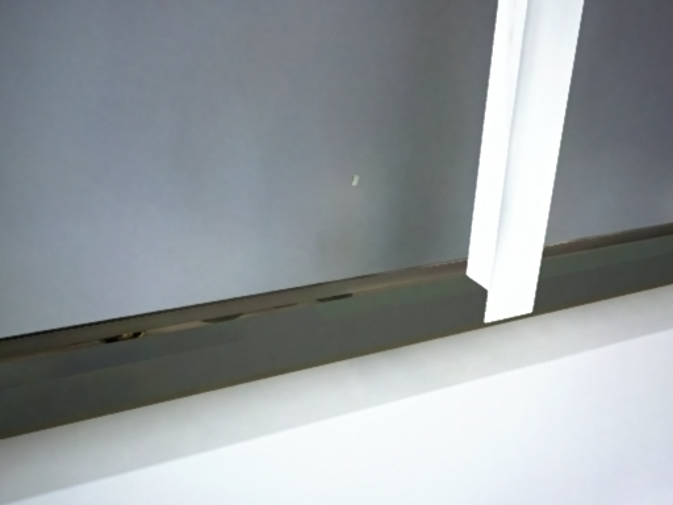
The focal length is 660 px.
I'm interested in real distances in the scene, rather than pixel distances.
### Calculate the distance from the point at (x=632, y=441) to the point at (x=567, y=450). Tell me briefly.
~12.9 cm

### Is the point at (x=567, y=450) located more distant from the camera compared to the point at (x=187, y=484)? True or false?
True.

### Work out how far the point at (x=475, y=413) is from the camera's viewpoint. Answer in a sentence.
The depth is 79.2 cm.

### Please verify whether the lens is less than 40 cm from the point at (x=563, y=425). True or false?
False.

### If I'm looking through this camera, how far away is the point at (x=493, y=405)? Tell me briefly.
Approximately 80.0 cm.

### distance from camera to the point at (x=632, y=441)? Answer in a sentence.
The depth is 95.7 cm.

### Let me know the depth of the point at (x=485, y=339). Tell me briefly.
85.1 cm, roughly.

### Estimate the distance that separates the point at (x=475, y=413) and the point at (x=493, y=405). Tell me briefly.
Roughly 2.6 cm.

